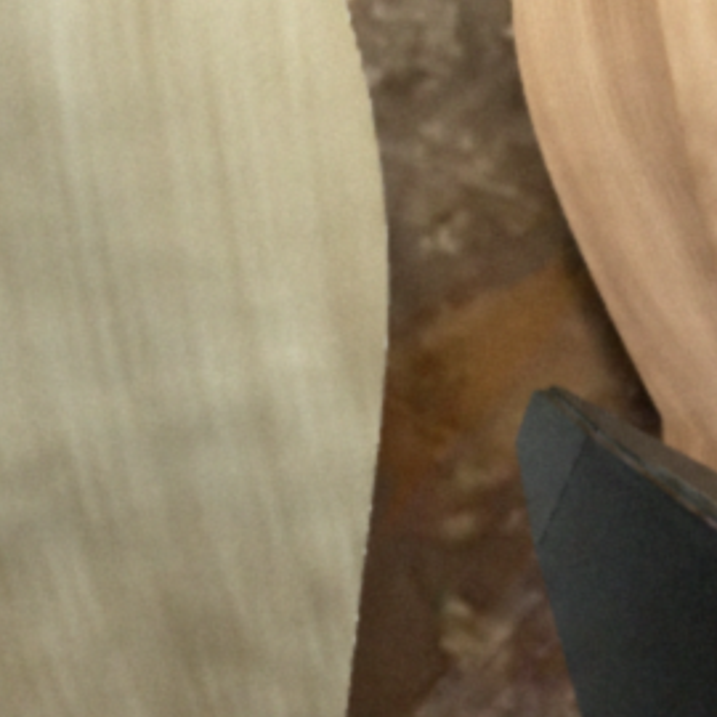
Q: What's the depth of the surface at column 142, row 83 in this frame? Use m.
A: 0.167 m
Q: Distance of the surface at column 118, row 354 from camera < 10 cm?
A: no
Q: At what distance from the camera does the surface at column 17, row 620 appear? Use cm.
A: 18.5 cm
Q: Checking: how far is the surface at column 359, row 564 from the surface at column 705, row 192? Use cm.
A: 6.9 cm
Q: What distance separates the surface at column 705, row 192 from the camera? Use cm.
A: 16.6 cm
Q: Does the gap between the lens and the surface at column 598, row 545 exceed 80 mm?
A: yes
